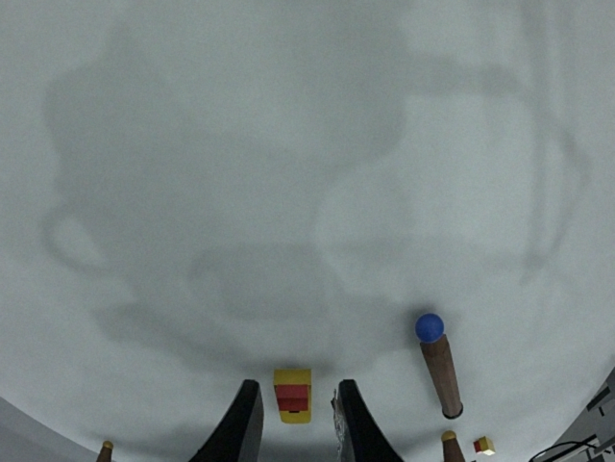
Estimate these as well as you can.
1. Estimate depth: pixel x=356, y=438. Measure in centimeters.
The distance between the lens and pixel x=356, y=438 is 8.3 centimeters.
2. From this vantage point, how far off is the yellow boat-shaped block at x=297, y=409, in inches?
The z-distance from the camera to the yellow boat-shaped block at x=297, y=409 is 4.9 inches.
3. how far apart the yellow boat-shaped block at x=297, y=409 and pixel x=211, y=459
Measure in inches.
distance from the yellow boat-shaped block at x=297, y=409 to pixel x=211, y=459 is roughly 2.3 inches
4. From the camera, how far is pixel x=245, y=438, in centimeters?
Along the camera's viewing axis, pixel x=245, y=438 is 8.6 centimeters out.
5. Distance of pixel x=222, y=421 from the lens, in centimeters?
Seen from the camera, pixel x=222, y=421 lies at a depth of 8.9 centimeters.
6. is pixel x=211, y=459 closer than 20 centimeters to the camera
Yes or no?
yes
